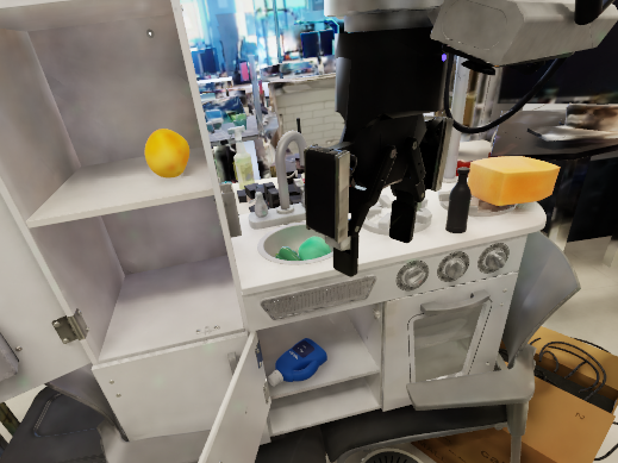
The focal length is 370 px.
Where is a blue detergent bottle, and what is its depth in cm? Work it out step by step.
Location: (301, 355)
Edge pixels: (282, 376), (320, 347)
Size in the image = √((320 - 282)² + (376 - 347)²) = 48 px
True size ≈ 9.9 cm
Distance = focal length · true size / size in the image = 370 · 9.9 / 48 = 76.3 cm
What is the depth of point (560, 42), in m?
0.18
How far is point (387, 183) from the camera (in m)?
0.28
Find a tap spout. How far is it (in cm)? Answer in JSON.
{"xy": [283, 141], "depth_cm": 69.8}
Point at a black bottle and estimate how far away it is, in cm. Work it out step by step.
Location: (459, 225)
Edge pixels: (455, 233), (464, 166)
Size in the image = √((464 - 455)² + (233 - 166)²) = 68 px
True size ≈ 10.8 cm
Distance = focal length · true size / size in the image = 370 · 10.8 / 68 = 58.8 cm
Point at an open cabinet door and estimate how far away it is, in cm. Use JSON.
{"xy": [243, 420], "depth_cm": 56.3}
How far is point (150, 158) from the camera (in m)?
0.53
